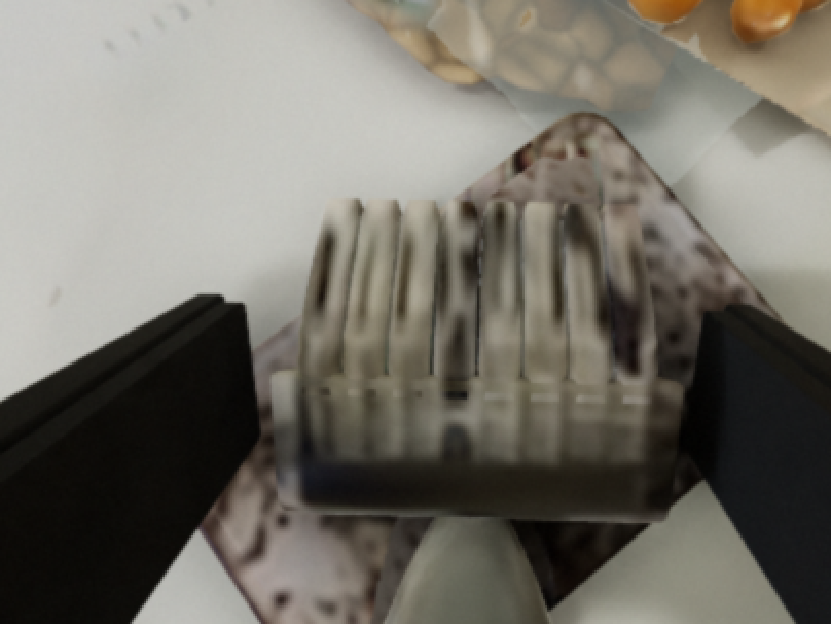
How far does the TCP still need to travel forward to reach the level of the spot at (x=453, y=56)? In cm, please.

4.2 centimeters

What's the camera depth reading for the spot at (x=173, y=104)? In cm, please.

10.7 centimeters

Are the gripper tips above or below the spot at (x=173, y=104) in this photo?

below

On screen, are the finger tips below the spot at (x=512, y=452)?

no

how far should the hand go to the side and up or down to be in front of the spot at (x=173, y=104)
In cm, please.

left: 6.5 centimeters, then up: 4.0 centimeters

